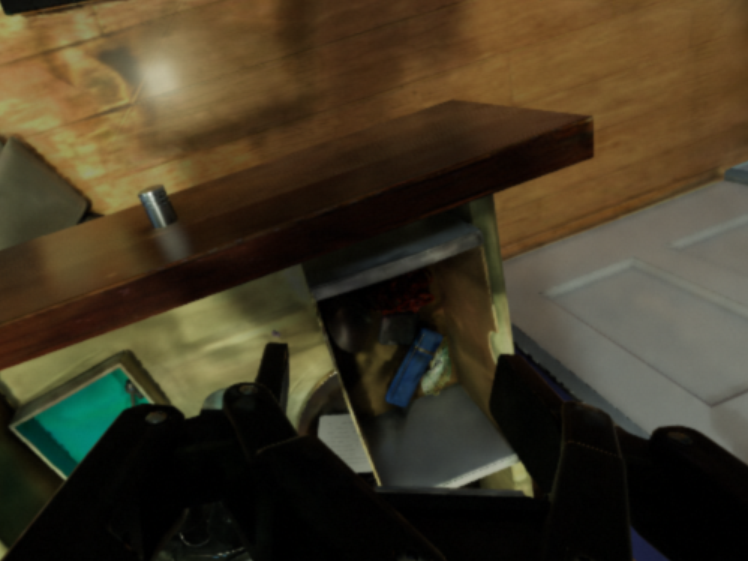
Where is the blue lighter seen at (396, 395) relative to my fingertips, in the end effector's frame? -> right 2.9 cm, down 8.9 cm and forward 14.1 cm
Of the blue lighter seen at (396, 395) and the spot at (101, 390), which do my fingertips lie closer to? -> the blue lighter seen at (396, 395)
